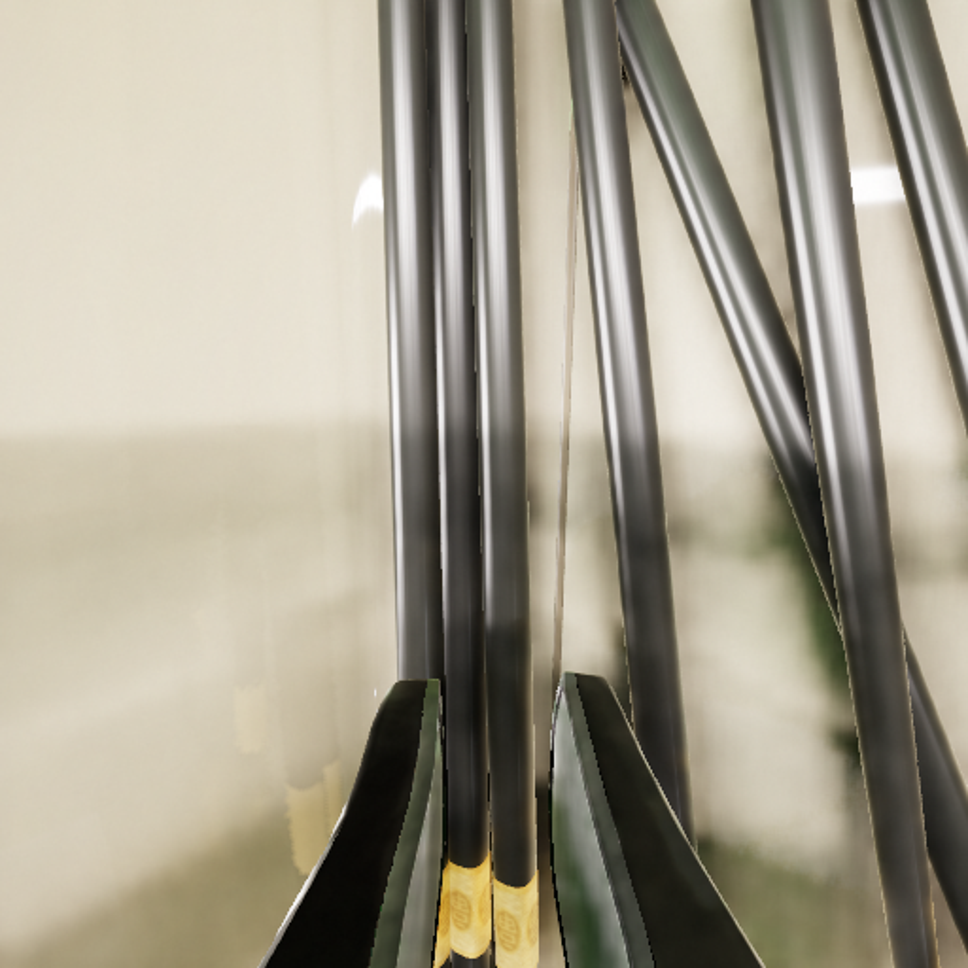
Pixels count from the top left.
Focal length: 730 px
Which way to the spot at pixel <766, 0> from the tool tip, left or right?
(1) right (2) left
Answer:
1
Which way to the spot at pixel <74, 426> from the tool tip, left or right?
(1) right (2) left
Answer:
2
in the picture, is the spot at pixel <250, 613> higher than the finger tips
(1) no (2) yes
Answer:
2
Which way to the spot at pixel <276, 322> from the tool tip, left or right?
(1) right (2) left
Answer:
2
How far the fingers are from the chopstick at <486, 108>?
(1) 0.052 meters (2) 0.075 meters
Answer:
2
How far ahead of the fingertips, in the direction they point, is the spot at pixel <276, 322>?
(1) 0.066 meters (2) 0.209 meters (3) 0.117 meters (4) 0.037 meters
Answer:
4
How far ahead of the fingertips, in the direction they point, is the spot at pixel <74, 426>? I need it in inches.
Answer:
0.5 inches
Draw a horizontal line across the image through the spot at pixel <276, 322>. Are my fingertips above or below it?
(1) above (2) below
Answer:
2
